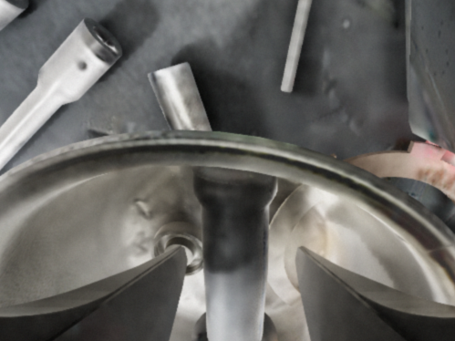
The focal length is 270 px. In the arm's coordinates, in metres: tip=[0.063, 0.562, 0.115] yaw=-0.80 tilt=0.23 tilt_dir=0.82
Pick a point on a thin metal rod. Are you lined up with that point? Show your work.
Thin metal rod: pixel (297, 32)
Spot straight below the gripper: (242, 232)
Error right in the picture ~ 0.025 m
Error up in the picture ~ 0.092 m
Picture right, in the arm's axes = (cos(yaw), sin(yaw)) = (cos(-0.80), sin(-0.80)) = (0.697, -0.717)
Picture up, in the arm's axes = (-sin(yaw), cos(yaw)) = (0.717, 0.697)
Move = error right * picture right + error up * picture up = 0.025 * (0.697, -0.717) + 0.092 * (0.717, 0.697) = (0.083, 0.046) m
Target = tip + move = (0.063, 0.562) + (0.083, 0.046) = (0.146, 0.608) m
Length of the move = sqrt(0.083**2 + 0.046**2) = 0.095 m
Lined up (within 0.02 m)? 0.095 >= 0.02, so no
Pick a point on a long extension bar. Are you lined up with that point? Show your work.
Long extension bar: pixel (62, 81)
Spot straight below the gripper: (242, 232)
Error right in the picture ~ -0.077 m
Error up in the picture ~ 0.073 m
Picture right, in the arm's axes = (cos(yaw), sin(yaw)) = (cos(-0.80), sin(-0.80)) = (0.697, -0.717)
Picture up, in the arm's axes = (-sin(yaw), cos(yaw)) = (0.717, 0.697)
Move = error right * picture right + error up * picture up = -0.077 * (0.697, -0.717) + 0.073 * (0.717, 0.697) = (-0.001, 0.106) m
Target = tip + move = (0.063, 0.562) + (-0.001, 0.106) = (0.062, 0.668) m
Length of the move = sqrt((-0.001)**2 + 0.106**2) = 0.106 m
Lined up (within 0.02 m)? 0.106 >= 0.02, so no
